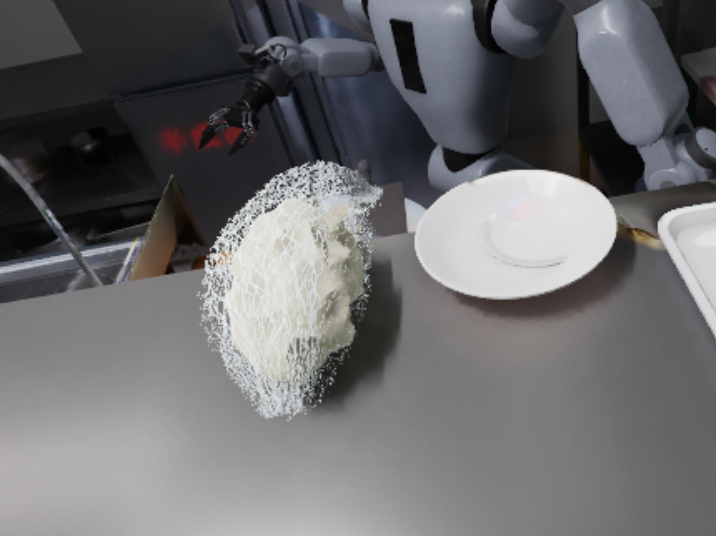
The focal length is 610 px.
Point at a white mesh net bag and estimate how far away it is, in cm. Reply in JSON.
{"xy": [273, 322], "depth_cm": 45.5}
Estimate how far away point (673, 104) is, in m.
0.75
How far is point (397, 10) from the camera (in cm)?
112.5
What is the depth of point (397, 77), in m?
1.24
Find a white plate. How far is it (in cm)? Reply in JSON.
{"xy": [485, 230], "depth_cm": 64.0}
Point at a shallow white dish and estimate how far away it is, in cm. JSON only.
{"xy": [586, 220], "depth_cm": 60.8}
